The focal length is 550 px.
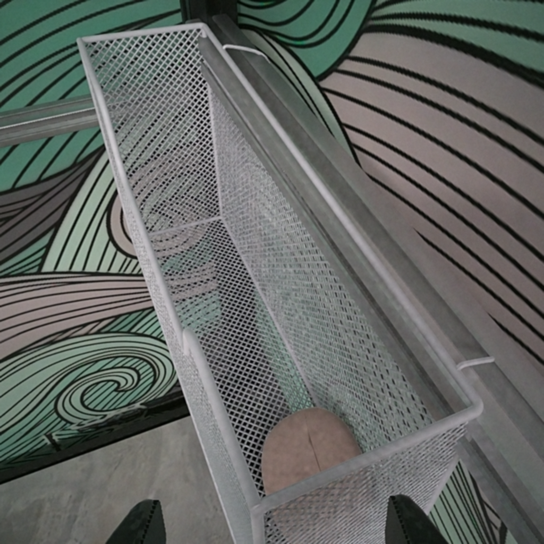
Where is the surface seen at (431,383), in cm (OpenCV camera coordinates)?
(5.2, 3.7, 17.9)

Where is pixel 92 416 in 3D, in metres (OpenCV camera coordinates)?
(-0.207, 0.166, 0.629)

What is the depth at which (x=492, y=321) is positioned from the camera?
0.571 feet

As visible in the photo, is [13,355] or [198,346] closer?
[198,346]

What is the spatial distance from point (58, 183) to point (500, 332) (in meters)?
0.346

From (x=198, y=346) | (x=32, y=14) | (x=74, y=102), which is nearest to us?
(x=198, y=346)

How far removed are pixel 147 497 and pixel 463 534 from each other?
0.368m

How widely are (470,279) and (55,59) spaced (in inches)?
11.57

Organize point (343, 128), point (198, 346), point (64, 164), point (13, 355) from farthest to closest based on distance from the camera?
point (13, 355)
point (64, 164)
point (343, 128)
point (198, 346)

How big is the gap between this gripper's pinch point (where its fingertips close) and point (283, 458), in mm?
171

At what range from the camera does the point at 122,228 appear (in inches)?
18.27

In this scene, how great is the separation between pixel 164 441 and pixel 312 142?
0.438 meters

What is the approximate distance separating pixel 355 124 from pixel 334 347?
10.3 cm

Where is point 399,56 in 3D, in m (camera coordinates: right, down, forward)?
(0.047, -0.080, 0.202)

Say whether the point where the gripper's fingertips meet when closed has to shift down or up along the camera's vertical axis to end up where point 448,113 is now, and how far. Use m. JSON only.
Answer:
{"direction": "up", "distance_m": 0.096}

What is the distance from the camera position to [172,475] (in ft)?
1.850

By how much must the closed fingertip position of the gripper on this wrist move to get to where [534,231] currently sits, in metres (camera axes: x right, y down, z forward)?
(0.079, -0.054, 0.068)

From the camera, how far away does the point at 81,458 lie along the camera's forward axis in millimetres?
579

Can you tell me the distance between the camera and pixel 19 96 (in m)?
0.359

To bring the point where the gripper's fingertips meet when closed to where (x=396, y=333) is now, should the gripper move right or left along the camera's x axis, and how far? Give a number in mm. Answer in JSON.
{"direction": "right", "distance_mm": 44}

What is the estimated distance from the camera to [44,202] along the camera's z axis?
419mm

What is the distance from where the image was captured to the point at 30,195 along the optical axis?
1.346 feet

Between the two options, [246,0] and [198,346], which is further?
[246,0]

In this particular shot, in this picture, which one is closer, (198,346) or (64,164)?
(198,346)

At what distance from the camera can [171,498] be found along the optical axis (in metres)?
0.548

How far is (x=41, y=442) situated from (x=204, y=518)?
0.734ft

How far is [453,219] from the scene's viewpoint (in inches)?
7.89
